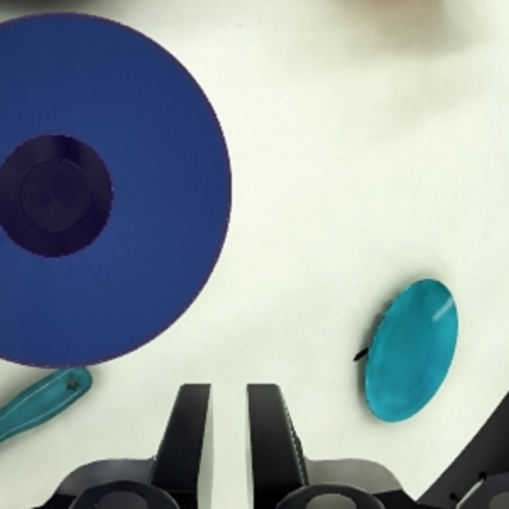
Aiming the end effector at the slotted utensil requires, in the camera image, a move down.
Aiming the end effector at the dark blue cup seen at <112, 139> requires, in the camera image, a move up.
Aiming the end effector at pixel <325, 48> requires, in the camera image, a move up.
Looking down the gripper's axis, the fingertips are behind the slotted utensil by 5.5 cm.
